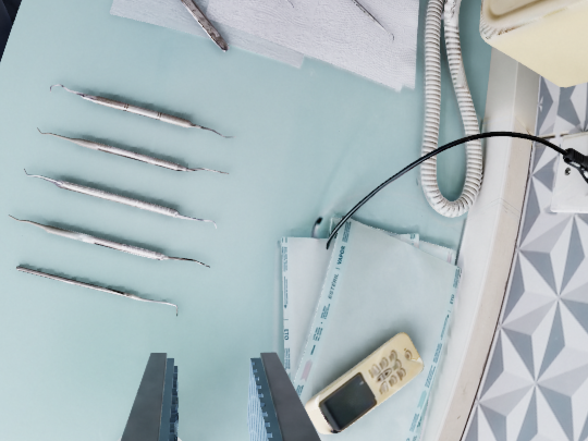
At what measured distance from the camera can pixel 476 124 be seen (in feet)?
1.794

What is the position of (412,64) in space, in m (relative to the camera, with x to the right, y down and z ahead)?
(0.130, -0.165, 0.535)

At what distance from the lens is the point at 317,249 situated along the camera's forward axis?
0.487 meters

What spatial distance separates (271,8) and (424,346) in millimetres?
365

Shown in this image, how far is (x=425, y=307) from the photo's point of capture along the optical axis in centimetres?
51.4

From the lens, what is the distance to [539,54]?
446 mm

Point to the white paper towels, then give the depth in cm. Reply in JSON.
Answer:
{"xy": [347, 41], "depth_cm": 50.8}

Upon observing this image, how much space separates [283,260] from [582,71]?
0.347m

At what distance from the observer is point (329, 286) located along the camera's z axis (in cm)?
48.0

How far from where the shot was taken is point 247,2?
471 mm

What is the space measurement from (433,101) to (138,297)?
355mm

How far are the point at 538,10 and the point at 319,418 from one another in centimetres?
40.0

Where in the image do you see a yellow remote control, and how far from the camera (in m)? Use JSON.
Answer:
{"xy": [379, 371], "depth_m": 0.466}

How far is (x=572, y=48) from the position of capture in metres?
0.413

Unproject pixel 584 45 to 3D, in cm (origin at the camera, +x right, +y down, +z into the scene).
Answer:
(26.3, -15.4, 40.0)

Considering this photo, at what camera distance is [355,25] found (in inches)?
20.12
